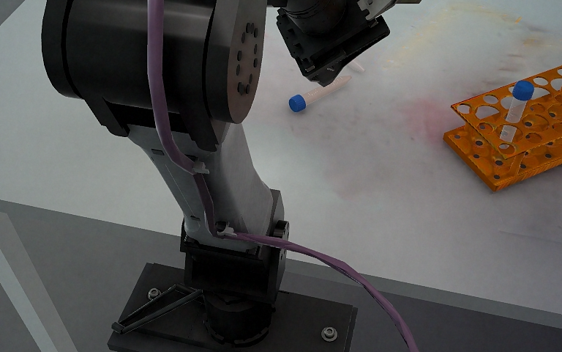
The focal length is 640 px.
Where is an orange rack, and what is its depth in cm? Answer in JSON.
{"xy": [491, 144], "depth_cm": 70.9}
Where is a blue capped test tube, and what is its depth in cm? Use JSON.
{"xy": [339, 80], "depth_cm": 85.9}
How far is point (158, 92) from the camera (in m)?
0.279
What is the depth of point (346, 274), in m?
0.491
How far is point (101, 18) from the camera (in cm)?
28.7
